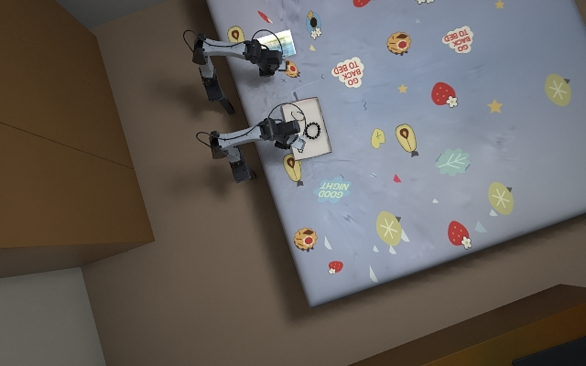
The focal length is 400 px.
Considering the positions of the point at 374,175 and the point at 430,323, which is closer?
the point at 374,175

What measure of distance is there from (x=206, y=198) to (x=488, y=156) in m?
1.672

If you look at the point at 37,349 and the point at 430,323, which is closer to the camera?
the point at 37,349

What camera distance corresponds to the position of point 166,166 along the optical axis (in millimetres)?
2673

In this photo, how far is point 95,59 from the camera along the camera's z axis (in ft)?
8.756

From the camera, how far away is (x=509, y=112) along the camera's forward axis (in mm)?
2045

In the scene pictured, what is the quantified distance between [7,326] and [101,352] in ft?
2.453

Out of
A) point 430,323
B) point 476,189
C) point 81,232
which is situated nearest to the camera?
point 81,232

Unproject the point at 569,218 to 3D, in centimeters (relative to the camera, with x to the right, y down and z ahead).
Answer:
(135.5, 17.3, 198.4)

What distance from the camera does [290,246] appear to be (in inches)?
80.03

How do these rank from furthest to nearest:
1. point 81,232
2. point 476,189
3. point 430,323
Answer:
point 430,323 > point 476,189 > point 81,232

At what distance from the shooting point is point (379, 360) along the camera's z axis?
2.297m

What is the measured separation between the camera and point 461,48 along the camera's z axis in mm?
2093

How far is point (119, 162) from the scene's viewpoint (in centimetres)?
248.1

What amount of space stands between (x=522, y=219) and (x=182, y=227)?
194.2cm

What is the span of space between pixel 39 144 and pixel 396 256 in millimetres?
1688

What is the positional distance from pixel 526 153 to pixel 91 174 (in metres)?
2.206

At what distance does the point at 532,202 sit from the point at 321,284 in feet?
3.603

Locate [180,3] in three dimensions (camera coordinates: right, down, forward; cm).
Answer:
(-78.0, -125.2, 281.2)

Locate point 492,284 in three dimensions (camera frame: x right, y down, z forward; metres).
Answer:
(1.211, 0.615, 2.458)

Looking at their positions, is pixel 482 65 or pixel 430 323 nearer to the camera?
pixel 482 65

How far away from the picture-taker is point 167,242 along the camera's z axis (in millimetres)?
2609

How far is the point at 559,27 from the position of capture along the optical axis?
2097 mm
